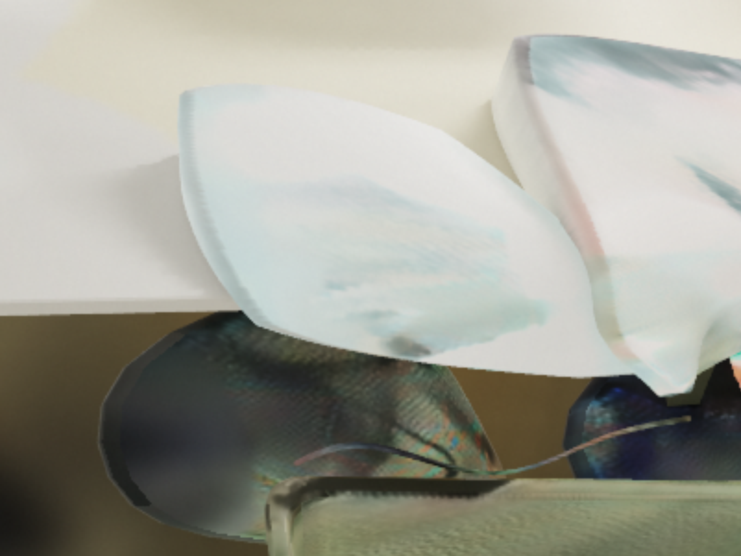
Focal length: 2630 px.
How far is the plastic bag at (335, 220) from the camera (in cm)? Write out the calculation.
Physical size ≈ 51.5 cm
Edge pixels: (181, 190), (587, 271)
Size in the image = sqrt((587 - 181)^2 + (271 - 190)^2) = 414 px
Distance from the camera = focal length * physical size / size in the image = 2630 * 51.5 / 414 = 327.2 cm
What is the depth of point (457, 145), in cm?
325.0
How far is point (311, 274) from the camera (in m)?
3.27
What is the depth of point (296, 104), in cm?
326.1
